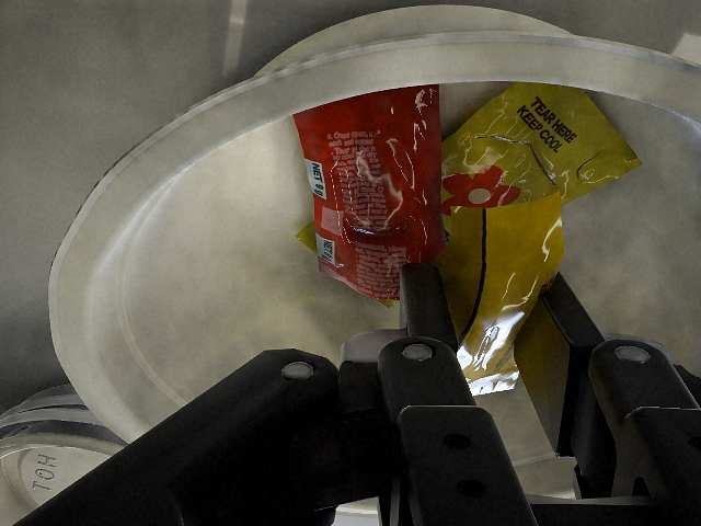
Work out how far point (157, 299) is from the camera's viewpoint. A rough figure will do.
Approximately 19 cm.
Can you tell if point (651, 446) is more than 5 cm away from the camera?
Yes.
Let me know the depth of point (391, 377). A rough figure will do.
Approximately 12 cm.
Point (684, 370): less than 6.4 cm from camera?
No.
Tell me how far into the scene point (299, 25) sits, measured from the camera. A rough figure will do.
About 17 cm from the camera.
